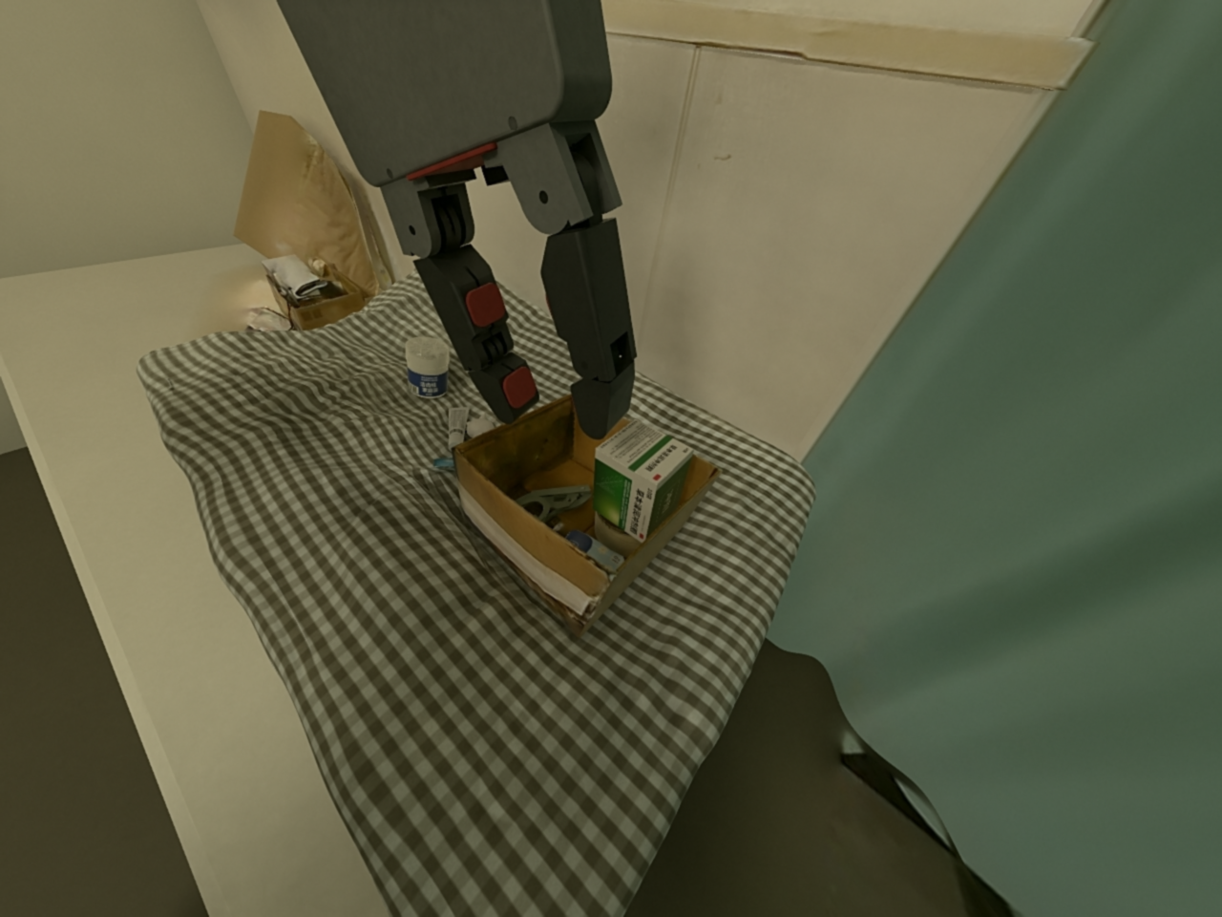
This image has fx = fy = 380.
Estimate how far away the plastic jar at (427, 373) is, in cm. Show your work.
Real size ≈ 9.8 cm
Edges: (427, 337), (427, 398)
Size in pixels = 398 − 337 = 61 px
Distance from the camera = focal length × real size ÷ size in pixels = 380 × 9.8 ÷ 61 = 61.0 cm
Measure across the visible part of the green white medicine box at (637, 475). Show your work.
Real size ≈ 10.9 cm
Edges: (613, 523), (660, 431)
Size in pixels = √((660 − 613)² + (523 − 431)²) = 103 px
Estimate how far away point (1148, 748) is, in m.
0.50
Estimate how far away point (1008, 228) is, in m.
0.35
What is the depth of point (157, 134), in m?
1.10
